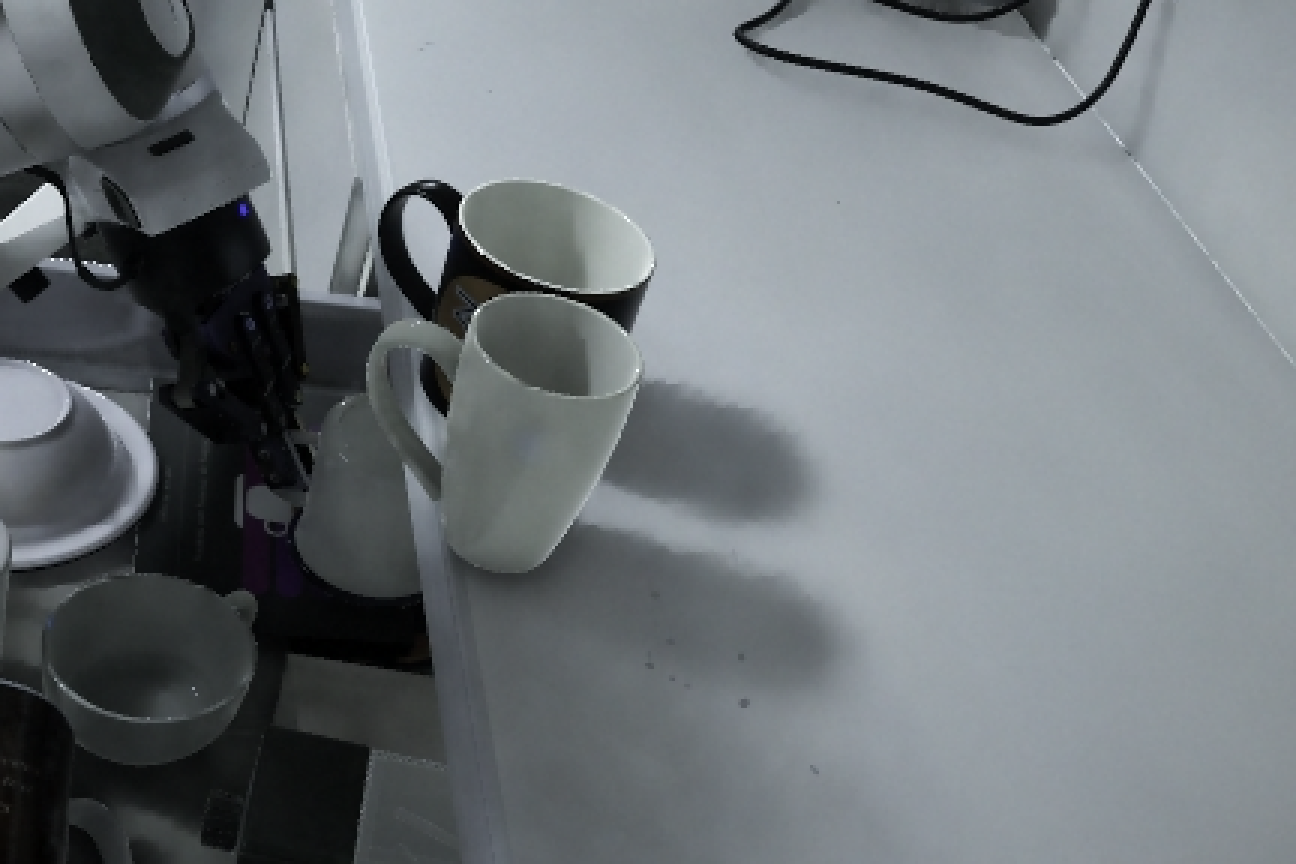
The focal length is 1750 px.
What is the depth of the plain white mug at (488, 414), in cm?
69.1
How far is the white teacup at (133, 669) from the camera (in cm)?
78.9
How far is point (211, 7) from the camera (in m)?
2.169
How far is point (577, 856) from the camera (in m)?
0.622
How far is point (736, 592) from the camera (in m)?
0.764
